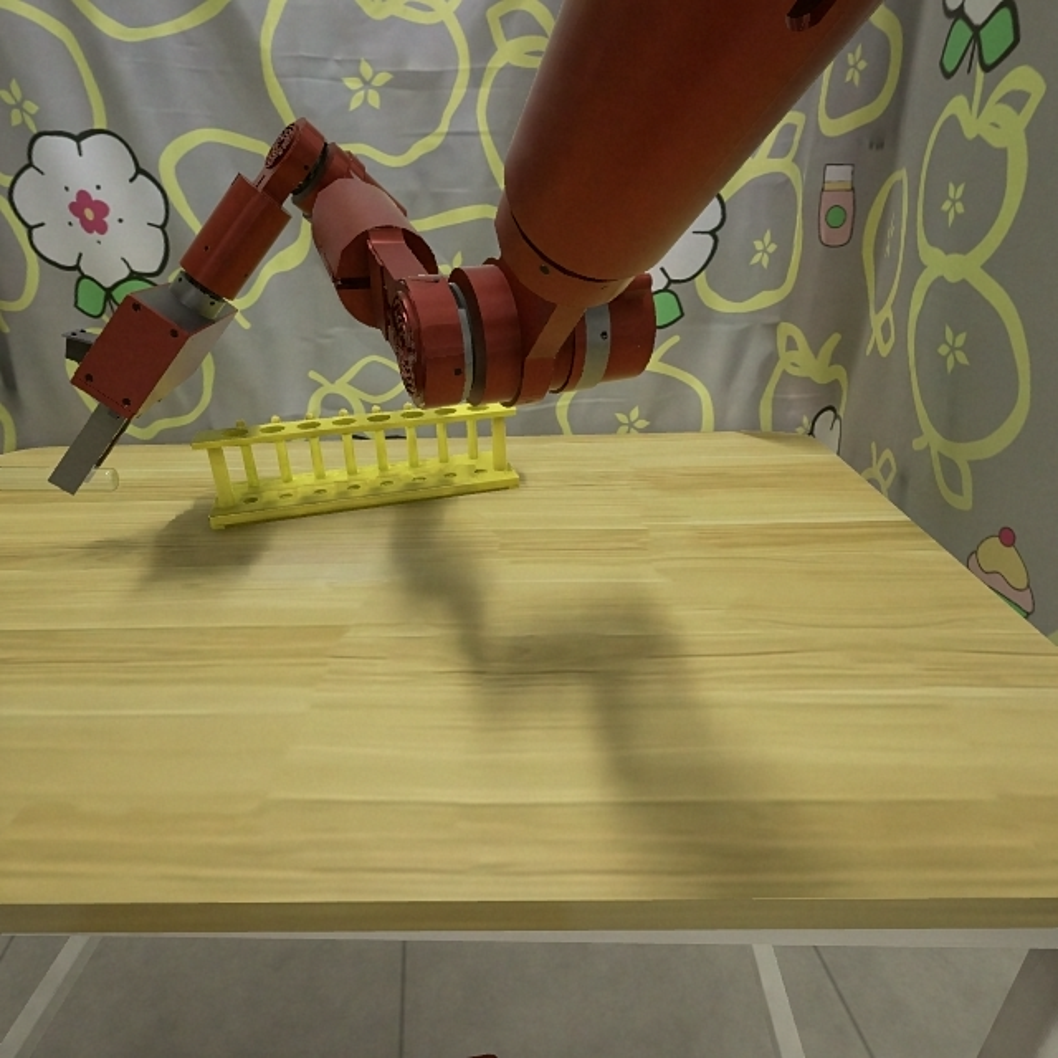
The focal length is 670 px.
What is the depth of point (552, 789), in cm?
33.1
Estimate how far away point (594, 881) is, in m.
0.286
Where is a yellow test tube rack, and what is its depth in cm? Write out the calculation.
Position in the image: (405, 488)
Edge pixels: (213, 476), (505, 436)
Size in the image = √((505 − 213)² + (476 − 436)²) = 295 px
True size ≈ 27.2 cm
Depth = focal length × true size ÷ size in the image = 670 × 27.2 ÷ 295 = 61.8 cm
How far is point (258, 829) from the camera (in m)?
0.315
